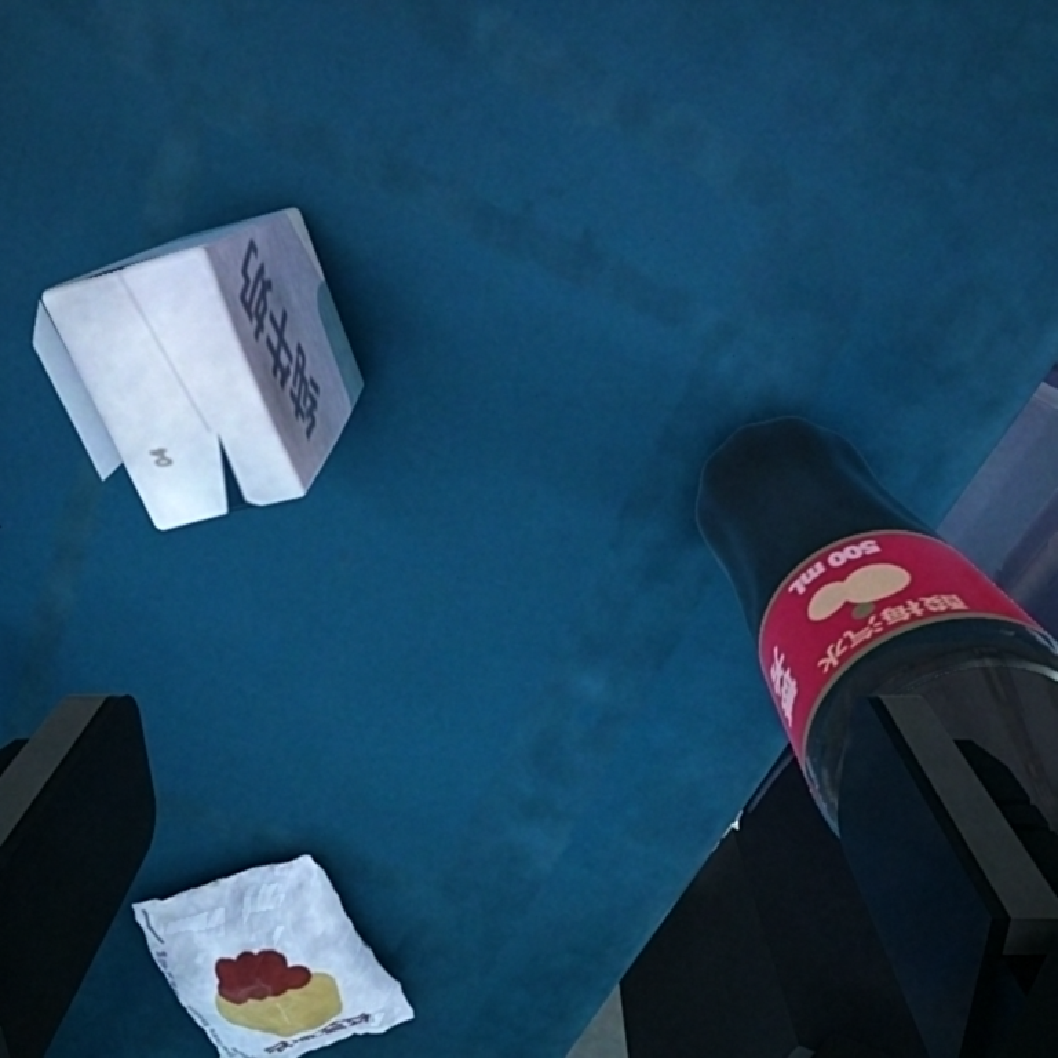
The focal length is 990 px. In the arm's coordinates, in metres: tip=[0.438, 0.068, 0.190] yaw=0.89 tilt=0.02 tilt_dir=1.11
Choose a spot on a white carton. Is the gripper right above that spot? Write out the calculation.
White carton: pixel (205, 430)
Going straight down, the gripper lands at: (505, 339)
Offset right in the image ≈ -0.072 m
Offset up in the image ≈ 0.002 m
Image right, in the arm's axes = (cos(yaw), sin(yaw)) = (cos(0.89), sin(0.89)) = (0.629, 0.777)
Image up, in the arm's axes = (-sin(yaw), cos(yaw)) = (-0.777, 0.629)
Move = offset right · image right + offset up · image up = -0.072 · (0.629, 0.777) + 0.002 · (-0.777, 0.629) = (-0.047, -0.055) m
Target = tip + move = (0.438, 0.068) + (-0.047, -0.055) = (0.391, 0.013) m
Length of the move = √((-0.047)² + (-0.055)²) = 0.072 m
Lined up (within 0.02 m)? 0.072 ≥ 0.02, so no
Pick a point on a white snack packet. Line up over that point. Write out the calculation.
White snack packet: pixel (216, 945)
Going straight down, the gripper lands at: (505, 339)
Offset right in the image ≈ -0.123 m
Offset up in the image ≈ -0.247 m
Image right, in the arm's axes = (cos(yaw), sin(yaw)) = (cos(0.89), sin(0.89)) = (0.629, 0.777)
Image up, in the arm's axes = (-sin(yaw), cos(yaw)) = (-0.777, 0.629)
Move = offset right · image right + offset up · image up = -0.123 · (0.629, 0.777) + (-0.247) · (-0.777, 0.629) = (0.115, -0.251) m
Target = tip + move = (0.438, 0.068) + (0.115, -0.251) = (0.553, -0.183) m
Length of the move = √(0.115² + (-0.251)²) = 0.276 m
Already lined up (within 0.02 m)? 0.276 ≥ 0.02, so no
